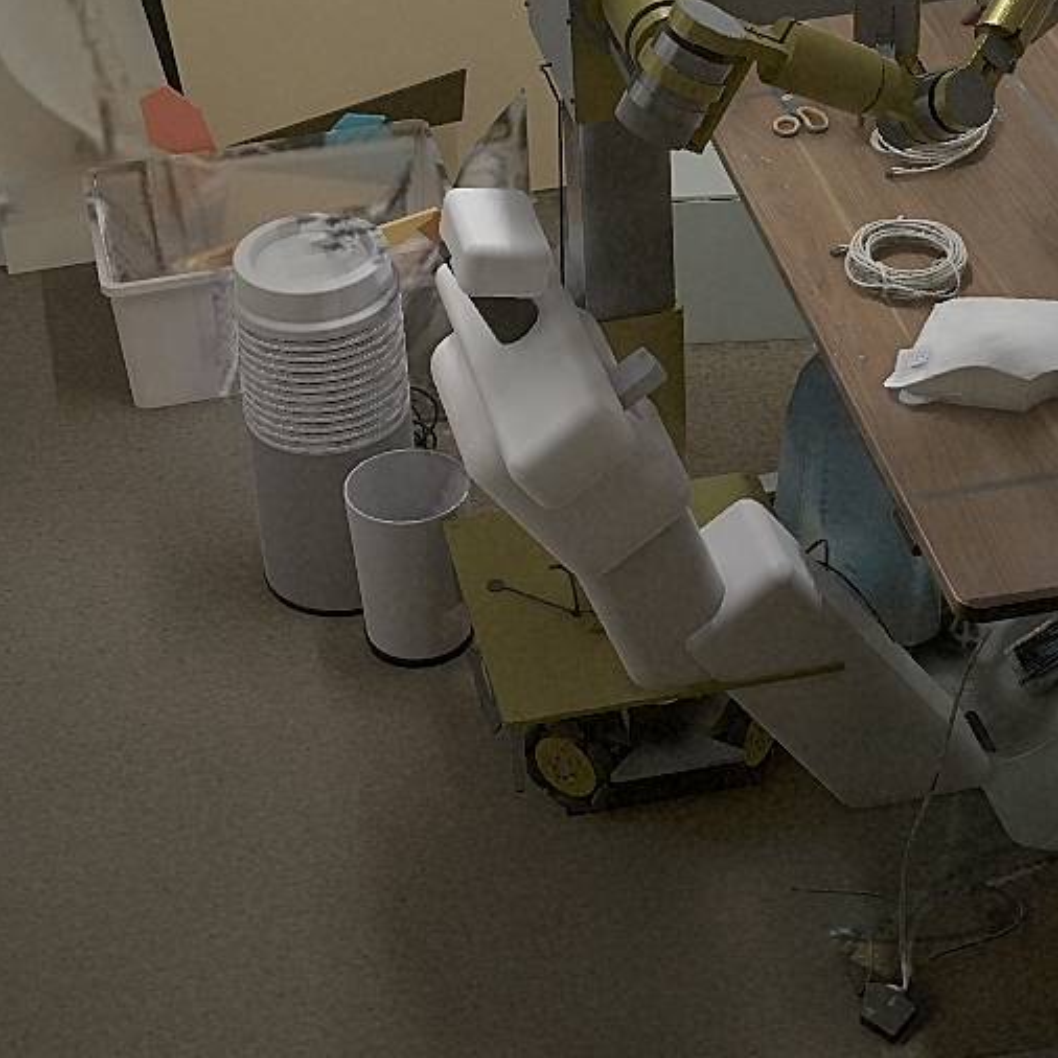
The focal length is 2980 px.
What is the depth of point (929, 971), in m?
4.138
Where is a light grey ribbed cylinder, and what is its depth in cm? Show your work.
Location: (310, 371)
Edges: (307, 213), (343, 616)
Size in the image = √((343 - 307)² + (616 - 213)²) = 405 px
Real size ≈ 66.7 cm
Depth = focal length · real size / size in the image = 2980 · 66.7 / 405 = 490.8 cm
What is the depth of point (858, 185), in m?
4.199
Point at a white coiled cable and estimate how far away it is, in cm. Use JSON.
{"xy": [946, 279], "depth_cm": 393.6}
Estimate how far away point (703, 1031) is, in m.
4.078
